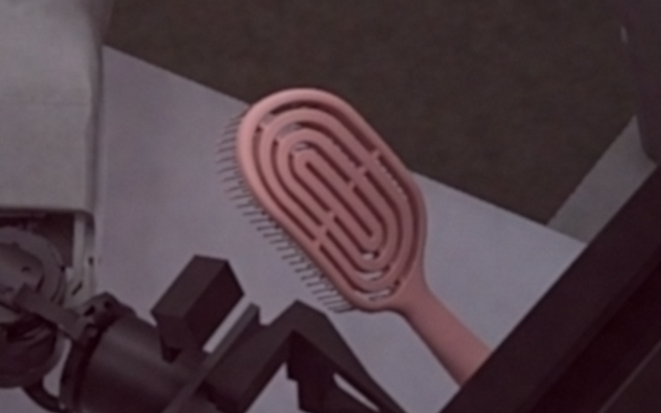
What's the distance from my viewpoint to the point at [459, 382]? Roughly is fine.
8 ft

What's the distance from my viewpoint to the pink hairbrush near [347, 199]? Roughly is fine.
8 ft

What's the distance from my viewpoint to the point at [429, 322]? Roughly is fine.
8 ft

